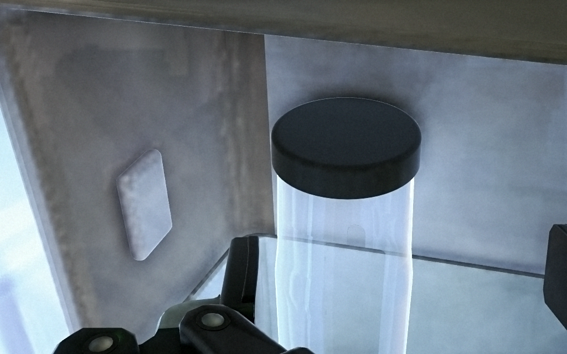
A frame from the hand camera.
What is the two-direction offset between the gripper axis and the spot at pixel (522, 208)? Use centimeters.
6.4 right, 1.6 down
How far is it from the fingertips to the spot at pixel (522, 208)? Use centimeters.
10.3
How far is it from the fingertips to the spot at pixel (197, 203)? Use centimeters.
11.2
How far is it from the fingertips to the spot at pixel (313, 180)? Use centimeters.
4.8
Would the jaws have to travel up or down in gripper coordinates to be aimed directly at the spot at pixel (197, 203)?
down
